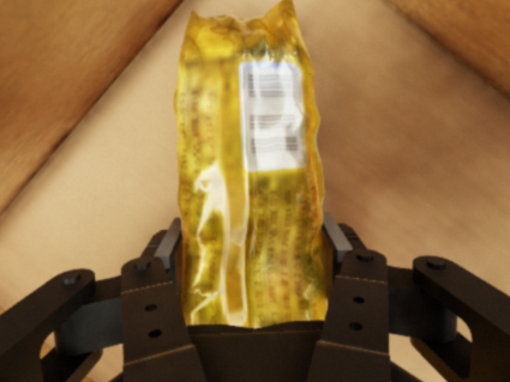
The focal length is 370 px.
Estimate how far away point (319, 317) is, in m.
0.125
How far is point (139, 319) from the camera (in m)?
0.077
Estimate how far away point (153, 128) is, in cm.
18.9
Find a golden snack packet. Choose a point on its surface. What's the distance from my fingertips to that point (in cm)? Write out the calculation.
Where the fingertips would meet: at (253, 241), depth ≈ 15.1 cm
Golden snack packet: at (246, 270), depth ≈ 12.2 cm
Ahead = object depth - fingertip depth = 12.2 - 15.1 = -2.9 cm
Right of the fingertips ≈ -0.2 cm
Down from the fingertips ≈ 0.2 cm
Straight-line distance = √(ahead² + right² + down²) = √((-2.9)² + (-0.2)² + 0.2²) = 2.9 cm
